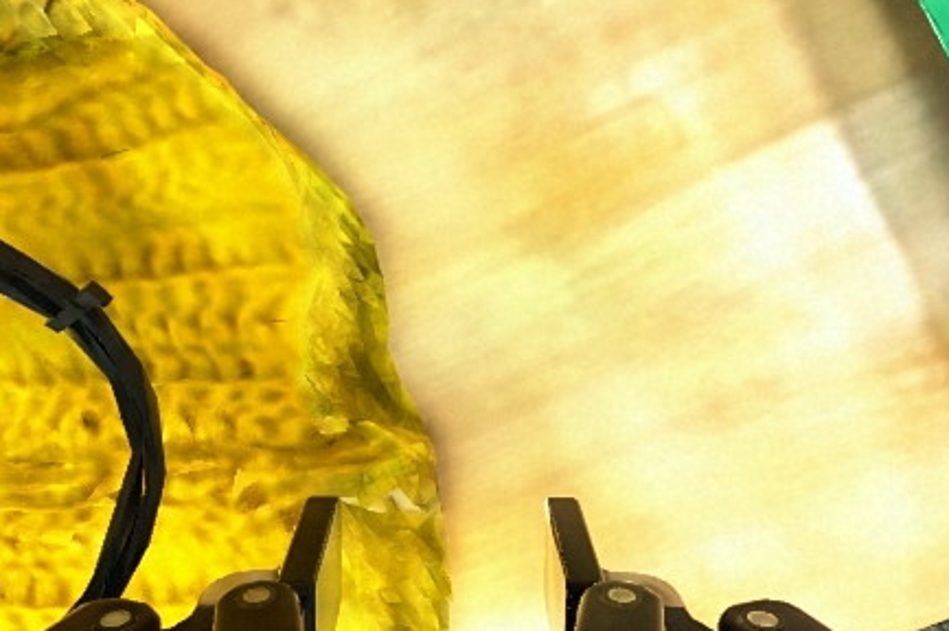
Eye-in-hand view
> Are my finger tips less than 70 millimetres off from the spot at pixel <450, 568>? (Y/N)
Y
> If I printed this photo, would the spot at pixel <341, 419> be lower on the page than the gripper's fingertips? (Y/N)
N
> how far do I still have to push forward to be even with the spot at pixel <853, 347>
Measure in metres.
0.010 metres
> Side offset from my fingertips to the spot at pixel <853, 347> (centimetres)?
right by 8.8 centimetres
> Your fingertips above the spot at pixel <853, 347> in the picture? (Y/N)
N
